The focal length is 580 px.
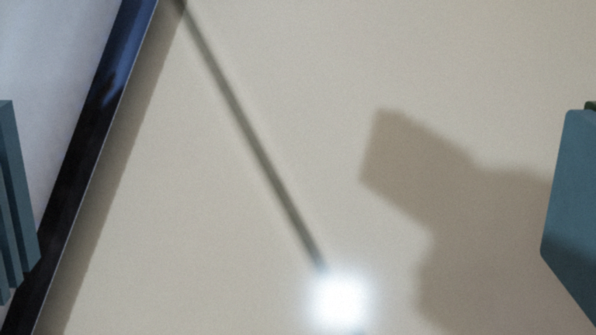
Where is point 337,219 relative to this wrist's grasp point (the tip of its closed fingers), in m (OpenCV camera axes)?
(0.015, 0.015, 0.110)

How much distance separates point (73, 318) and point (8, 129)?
164mm

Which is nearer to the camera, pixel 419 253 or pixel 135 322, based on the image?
pixel 419 253

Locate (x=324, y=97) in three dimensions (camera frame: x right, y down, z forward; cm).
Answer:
(0.9, -2.4, 19.6)

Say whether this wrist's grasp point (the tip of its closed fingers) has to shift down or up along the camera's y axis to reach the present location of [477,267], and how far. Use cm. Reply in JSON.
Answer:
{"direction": "down", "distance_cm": 2.8}

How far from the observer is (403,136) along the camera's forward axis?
0.614 ft

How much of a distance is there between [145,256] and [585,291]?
0.551ft

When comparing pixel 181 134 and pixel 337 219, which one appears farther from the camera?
pixel 181 134

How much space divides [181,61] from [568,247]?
166 millimetres

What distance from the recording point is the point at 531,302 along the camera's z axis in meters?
0.171

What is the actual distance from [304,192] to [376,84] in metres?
0.043

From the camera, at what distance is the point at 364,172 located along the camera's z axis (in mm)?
190

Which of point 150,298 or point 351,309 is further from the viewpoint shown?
point 150,298

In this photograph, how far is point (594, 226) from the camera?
0.071m

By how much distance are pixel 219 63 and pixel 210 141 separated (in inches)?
1.13

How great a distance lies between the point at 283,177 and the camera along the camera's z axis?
199 mm

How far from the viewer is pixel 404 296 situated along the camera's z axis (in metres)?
0.183

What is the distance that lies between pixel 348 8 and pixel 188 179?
82mm

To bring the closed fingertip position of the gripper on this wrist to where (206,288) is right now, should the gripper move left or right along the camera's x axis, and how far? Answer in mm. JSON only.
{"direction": "left", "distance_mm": 31}

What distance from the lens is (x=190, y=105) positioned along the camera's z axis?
0.212 metres

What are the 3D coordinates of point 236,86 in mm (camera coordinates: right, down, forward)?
(-22, -29, 207)

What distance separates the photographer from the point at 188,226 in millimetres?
208

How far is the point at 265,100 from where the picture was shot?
203mm

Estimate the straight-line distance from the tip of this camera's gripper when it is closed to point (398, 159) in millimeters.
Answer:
110

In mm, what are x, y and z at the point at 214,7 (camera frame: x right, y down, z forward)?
(-31, -59, 213)
